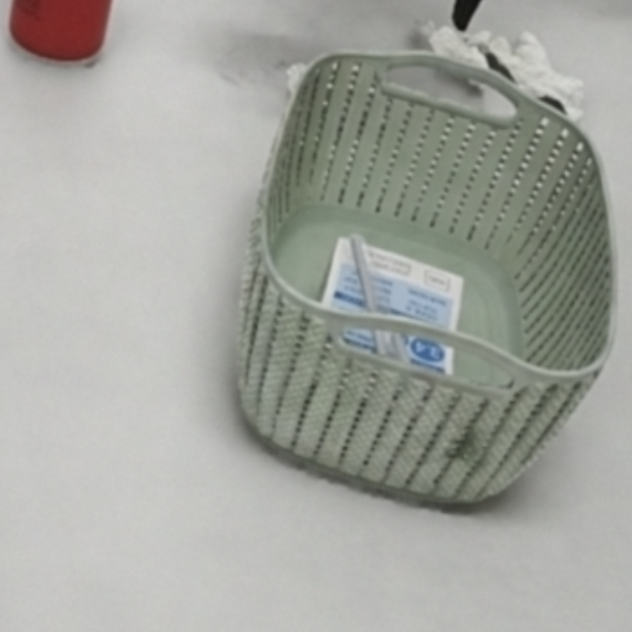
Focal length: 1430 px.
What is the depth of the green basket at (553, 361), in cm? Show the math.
Physical size: about 15.8 cm
Opposite edges: (250, 231), (615, 322)
Size in pixels = sqrt((615 - 250)^2 + (322 - 231)^2) = 376 px
Distance = focal length * physical size / size in pixels = 1430 * 15.8 / 376 = 60.1 cm
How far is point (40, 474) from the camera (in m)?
0.58
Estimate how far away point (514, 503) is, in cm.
62.3
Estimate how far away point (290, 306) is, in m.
0.55
